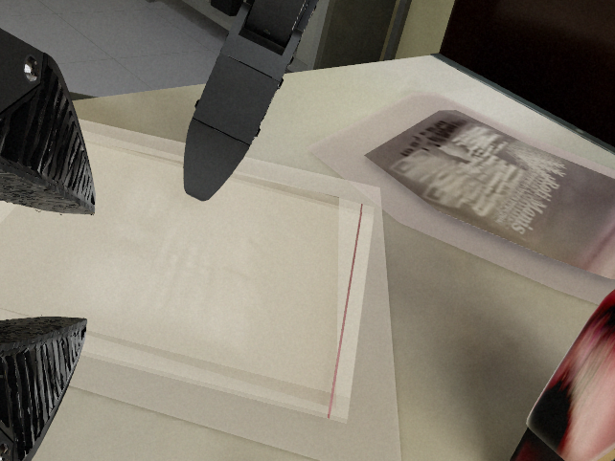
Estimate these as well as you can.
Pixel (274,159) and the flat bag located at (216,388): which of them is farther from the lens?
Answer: Pixel (274,159).
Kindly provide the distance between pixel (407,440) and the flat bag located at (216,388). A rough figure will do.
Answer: ~7 cm.
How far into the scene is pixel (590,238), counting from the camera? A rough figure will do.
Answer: ~43 cm.
